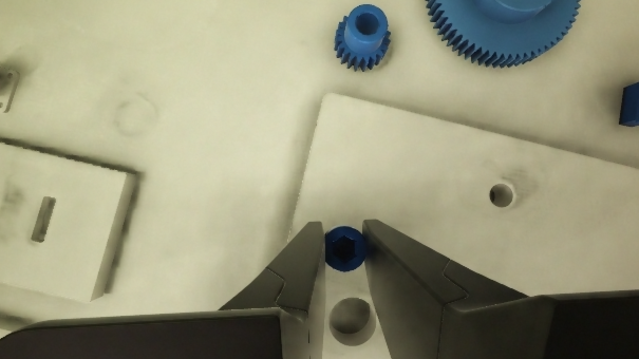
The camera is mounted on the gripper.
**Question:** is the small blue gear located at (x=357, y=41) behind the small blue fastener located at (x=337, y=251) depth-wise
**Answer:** yes

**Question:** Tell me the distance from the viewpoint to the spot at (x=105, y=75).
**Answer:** 15.5 cm

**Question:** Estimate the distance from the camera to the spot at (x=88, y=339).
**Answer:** 3.5 cm

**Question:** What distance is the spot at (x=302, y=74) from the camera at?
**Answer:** 15.8 cm

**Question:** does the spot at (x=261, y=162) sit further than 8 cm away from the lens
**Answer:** yes

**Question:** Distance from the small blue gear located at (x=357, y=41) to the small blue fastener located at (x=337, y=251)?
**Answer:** 7.9 cm

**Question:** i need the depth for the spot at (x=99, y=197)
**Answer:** 14.3 cm

